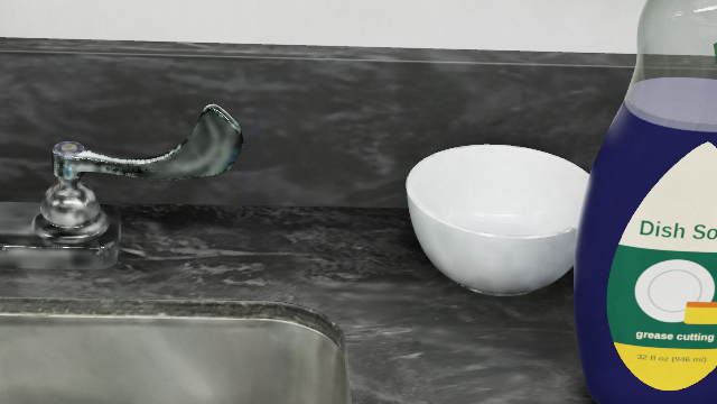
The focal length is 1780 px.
range to the faucet handle near column 202, row 162	39.7 inches
measured depth of the white bowl near column 482, row 233	39.0 inches
camera range to pixel column 598, row 277	35.6 inches
camera-to-pixel column 221, row 37 distance	42.8 inches
